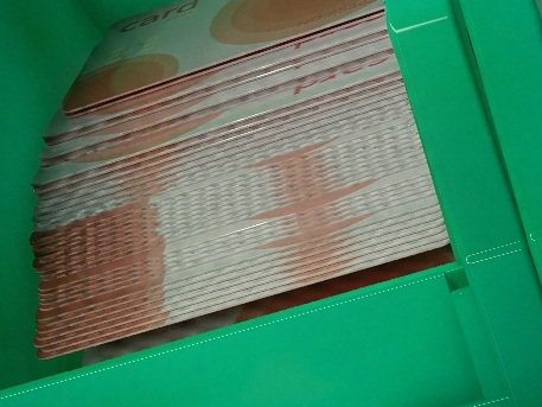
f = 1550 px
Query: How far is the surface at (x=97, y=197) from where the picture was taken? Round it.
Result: 32 centimetres
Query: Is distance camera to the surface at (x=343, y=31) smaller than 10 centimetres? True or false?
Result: false
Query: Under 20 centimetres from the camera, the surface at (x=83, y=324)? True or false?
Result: false
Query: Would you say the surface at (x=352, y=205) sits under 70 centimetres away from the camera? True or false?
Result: true
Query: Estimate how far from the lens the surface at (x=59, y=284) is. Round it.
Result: 31 centimetres
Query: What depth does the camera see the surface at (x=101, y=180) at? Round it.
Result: 32 centimetres
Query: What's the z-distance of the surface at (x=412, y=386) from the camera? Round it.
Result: 24 centimetres
